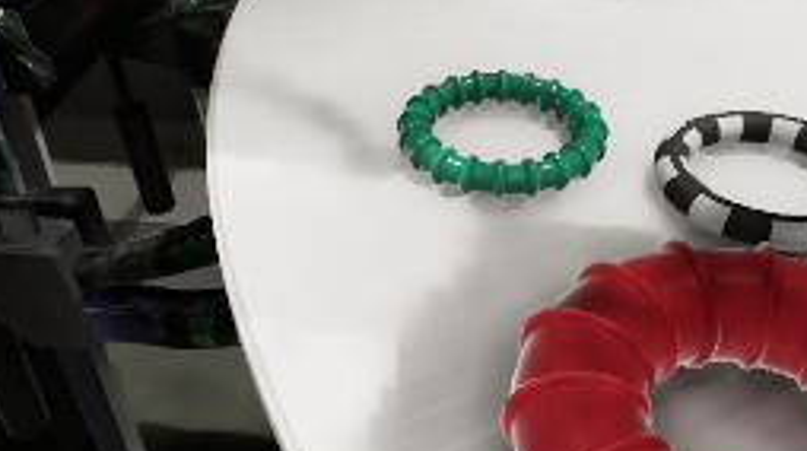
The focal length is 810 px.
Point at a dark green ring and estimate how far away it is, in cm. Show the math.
Position in the image: (446, 166)
Endpoints: (400, 134), (609, 134)
Size in the image = 609 - 400 = 209 px
Real size ≈ 6.2 cm
Depth = focal length * real size / size in the image = 810 * 6.2 / 209 = 24.0 cm
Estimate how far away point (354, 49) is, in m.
0.312
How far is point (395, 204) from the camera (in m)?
0.235
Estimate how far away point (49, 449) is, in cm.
61.6
